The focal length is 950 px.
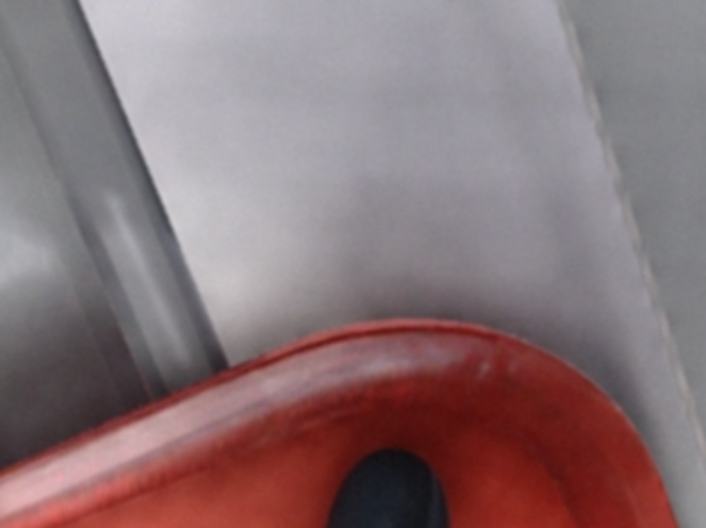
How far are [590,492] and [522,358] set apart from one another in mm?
35

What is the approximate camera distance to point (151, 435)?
0.568 feet

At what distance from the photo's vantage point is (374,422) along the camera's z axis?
0.191 meters

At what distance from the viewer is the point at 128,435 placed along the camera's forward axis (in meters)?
0.173

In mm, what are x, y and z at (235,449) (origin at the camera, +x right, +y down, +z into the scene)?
(-23, 36, 187)

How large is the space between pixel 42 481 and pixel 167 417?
0.025 m

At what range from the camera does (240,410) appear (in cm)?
17.4

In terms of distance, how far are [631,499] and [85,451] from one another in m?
0.103

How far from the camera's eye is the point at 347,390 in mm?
181

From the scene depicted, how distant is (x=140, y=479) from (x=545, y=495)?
0.268 feet

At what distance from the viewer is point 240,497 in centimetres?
19.2

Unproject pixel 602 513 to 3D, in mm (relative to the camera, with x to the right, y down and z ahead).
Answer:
(50, 50, 190)

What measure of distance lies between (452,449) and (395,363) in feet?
0.098

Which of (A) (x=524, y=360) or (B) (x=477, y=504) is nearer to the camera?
(A) (x=524, y=360)

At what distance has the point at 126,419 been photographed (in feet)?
0.568

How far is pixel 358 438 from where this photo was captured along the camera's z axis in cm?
19.2

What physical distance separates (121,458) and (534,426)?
0.078 m

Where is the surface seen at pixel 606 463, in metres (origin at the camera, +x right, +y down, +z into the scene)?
(0.048, 0.038, 0.182)

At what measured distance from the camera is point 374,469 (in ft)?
0.583
